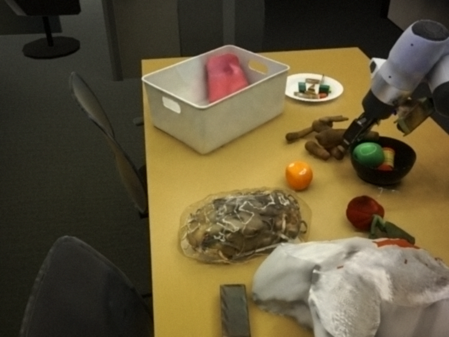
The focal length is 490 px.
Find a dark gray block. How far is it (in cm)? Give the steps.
Position in the image: (230, 294)
Opposite edges: (221, 311), (247, 310)
Size in the image = √((247 - 221)² + (311 - 310)²) = 26 px
True size ≈ 5.0 cm
Distance = focal length · true size / size in the image = 490 · 5.0 / 26 = 94.2 cm
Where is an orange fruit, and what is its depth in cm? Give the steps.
Position in the image: (301, 178)
Opposite edges: (299, 161), (299, 189)
Size in the image = 189 - 161 = 28 px
True size ≈ 7.5 cm
Distance = focal length · true size / size in the image = 490 · 7.5 / 28 = 131.2 cm
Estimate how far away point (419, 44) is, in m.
0.966
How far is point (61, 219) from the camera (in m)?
2.747
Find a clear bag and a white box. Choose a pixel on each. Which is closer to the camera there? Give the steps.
Clear bag: at (247, 219), depth ≈ 102.5 cm
White box: at (190, 115), depth ≈ 136.5 cm
Depths: 102.5 < 136.5
Closer: clear bag
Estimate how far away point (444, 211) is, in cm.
120.2
